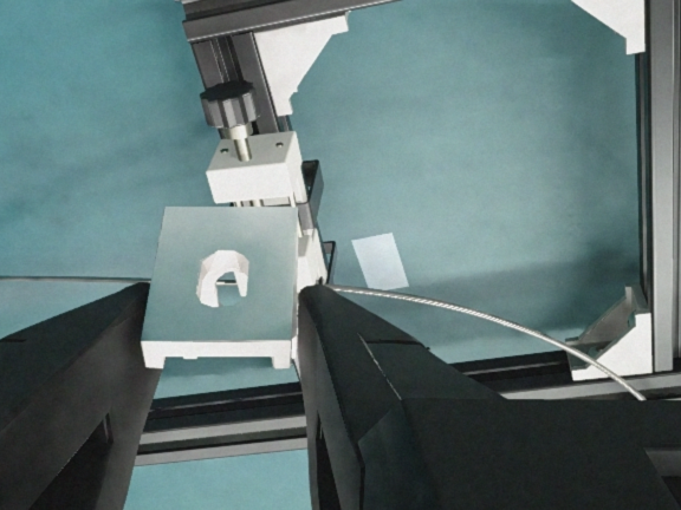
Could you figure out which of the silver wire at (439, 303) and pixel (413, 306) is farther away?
pixel (413, 306)
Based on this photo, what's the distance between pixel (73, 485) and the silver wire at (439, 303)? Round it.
approximately 0.19 m
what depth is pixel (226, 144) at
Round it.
approximately 0.27 m
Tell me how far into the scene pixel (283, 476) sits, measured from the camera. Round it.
approximately 0.41 m
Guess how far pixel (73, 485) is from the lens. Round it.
approximately 0.10 m
